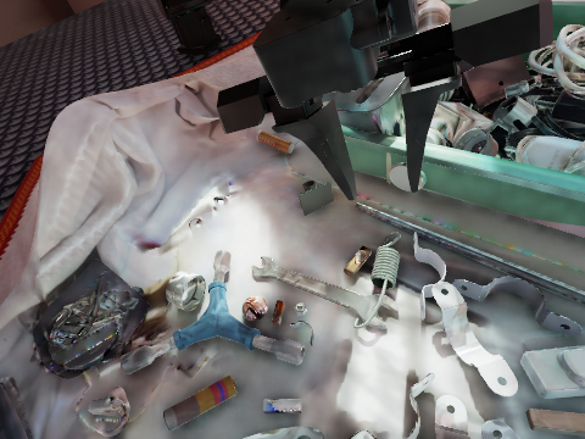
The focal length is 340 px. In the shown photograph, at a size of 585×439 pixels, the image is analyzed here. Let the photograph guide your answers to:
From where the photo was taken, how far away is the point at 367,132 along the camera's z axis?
1.017 feet

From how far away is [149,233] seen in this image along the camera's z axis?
35.4 centimetres

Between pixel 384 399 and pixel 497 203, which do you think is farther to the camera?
pixel 497 203

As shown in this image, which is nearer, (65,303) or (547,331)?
(547,331)

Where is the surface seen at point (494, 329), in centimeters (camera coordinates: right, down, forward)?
(14.2, 7.8, 24.7)

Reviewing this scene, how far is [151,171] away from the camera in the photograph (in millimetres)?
387

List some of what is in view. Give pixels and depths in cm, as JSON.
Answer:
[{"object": "coil spring", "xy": [384, 260], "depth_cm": 27.9}, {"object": "saddle clip", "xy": [447, 427], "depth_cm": 20.8}]

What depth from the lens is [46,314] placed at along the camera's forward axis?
301 millimetres

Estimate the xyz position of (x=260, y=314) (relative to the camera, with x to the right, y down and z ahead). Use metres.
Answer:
(-0.027, 0.077, 0.279)

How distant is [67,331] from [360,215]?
281 millimetres

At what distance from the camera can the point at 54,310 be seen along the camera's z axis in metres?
0.302

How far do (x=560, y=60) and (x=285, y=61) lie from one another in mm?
307

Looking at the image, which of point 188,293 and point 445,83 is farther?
point 188,293

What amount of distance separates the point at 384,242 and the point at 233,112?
0.559 feet

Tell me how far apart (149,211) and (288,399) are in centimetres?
23.7

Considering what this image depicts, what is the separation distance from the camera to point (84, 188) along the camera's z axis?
1.102 feet

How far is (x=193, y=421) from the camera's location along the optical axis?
0.239 m

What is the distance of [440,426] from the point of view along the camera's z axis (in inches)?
8.23
